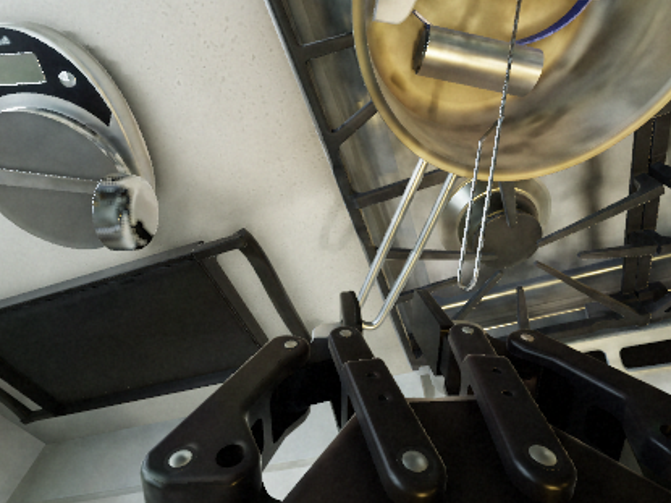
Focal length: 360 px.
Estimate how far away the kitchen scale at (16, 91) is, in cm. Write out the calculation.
Actual span: about 12.2 cm
Edges: (40, 174), (60, 32)
Apparent span = sqrt((60 - 40)^2 + (174 - 32)^2) = 143 px
Depth = focal length * actual span / apparent span = 360 * 12.2 / 143 = 30.7 cm
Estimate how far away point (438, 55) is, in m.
0.237
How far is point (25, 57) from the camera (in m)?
0.296
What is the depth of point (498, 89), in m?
0.254
